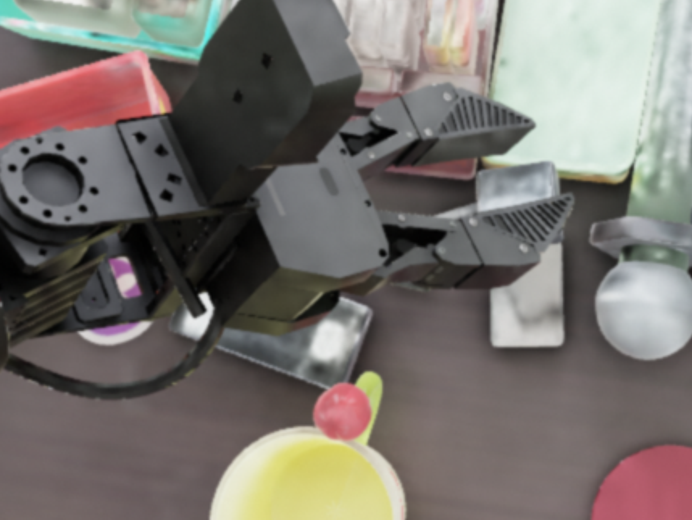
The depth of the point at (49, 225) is 36.9 cm.
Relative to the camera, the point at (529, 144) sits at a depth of 61.8 cm.
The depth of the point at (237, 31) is 37.1 cm.
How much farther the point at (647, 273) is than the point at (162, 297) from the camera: 11.9 cm.
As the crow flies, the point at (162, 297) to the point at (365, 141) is 11.2 cm.
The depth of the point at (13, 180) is 37.0 cm.
